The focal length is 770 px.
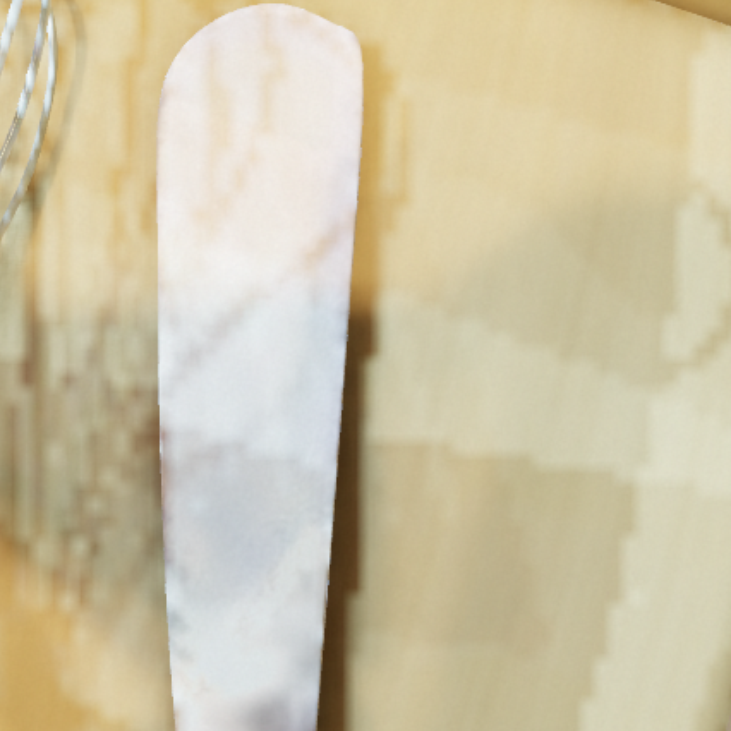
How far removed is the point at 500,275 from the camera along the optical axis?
13.3cm

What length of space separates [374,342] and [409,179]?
31mm

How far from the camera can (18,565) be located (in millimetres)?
125

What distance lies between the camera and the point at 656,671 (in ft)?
0.39

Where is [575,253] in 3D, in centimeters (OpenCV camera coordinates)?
(3.7, -2.0, 13.4)

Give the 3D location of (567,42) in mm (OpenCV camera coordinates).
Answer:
(40, -65, 143)

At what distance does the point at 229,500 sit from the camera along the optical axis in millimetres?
122

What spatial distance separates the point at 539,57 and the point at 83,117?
0.09m

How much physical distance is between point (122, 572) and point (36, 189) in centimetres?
7.4

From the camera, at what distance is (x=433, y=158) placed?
138mm

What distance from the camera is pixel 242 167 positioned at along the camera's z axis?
0.438 feet

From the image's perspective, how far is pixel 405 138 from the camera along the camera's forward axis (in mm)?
139

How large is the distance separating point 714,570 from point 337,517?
0.220 feet

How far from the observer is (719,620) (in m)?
0.12

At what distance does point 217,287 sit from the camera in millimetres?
129

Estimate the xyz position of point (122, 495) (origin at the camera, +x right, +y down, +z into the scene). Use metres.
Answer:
(-0.042, 0.022, 0.127)
